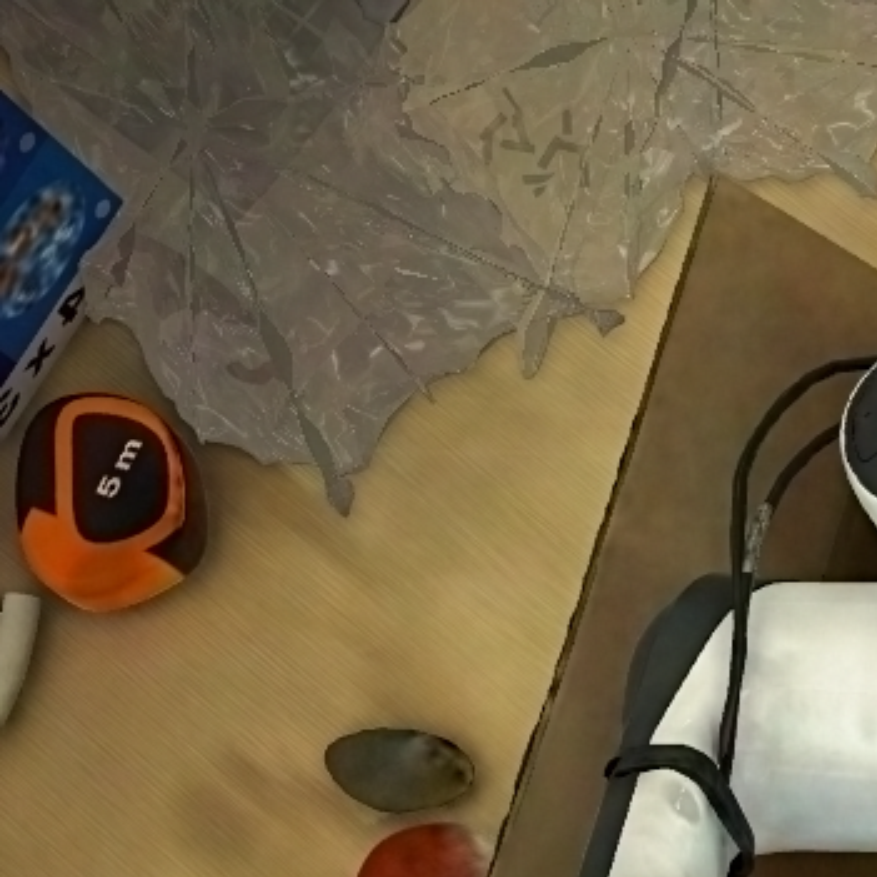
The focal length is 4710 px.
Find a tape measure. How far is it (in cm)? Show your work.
Pixel: (133, 470)
Opposite edges: (97, 392), (124, 606)
Size in the image = sqrt((124 - 97)^2 + (606 - 392)^2) = 216 px
Actual size: about 10.1 cm
Depth = focal length * actual size / size in the image = 4710 * 10.1 / 216 = 220.2 cm
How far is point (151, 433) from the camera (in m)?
2.18
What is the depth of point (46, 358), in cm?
223.7
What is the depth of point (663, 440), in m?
1.78
